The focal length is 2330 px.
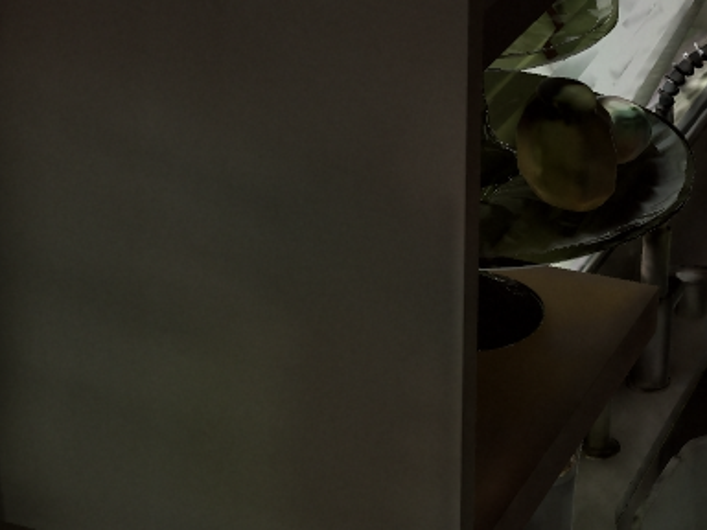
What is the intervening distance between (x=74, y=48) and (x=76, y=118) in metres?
0.04

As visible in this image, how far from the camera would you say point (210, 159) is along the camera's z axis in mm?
1319

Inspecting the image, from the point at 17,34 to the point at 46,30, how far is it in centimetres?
2.1

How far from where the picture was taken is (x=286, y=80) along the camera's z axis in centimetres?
127.5

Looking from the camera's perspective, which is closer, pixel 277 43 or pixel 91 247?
pixel 277 43

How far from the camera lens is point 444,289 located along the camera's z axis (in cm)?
129.1

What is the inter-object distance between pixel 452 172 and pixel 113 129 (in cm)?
21.0

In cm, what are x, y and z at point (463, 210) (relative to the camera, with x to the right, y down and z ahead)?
(5.9, -2.9, 126.4)

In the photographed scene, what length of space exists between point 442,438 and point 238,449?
0.14 m

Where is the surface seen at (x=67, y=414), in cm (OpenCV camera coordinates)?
(-17.8, 9.3, 144.8)

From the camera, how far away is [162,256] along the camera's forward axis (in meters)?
1.36

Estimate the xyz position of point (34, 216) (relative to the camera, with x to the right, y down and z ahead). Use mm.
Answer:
(-190, -29, 1390)

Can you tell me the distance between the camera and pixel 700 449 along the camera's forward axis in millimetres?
2579

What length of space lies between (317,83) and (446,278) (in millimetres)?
129

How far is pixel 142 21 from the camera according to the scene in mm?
1297

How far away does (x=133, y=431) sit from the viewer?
1.43 m

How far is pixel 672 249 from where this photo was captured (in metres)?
2.93

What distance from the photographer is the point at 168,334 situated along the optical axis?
1386 mm

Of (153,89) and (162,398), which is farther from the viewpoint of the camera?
(162,398)

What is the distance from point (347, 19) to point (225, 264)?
0.594 ft
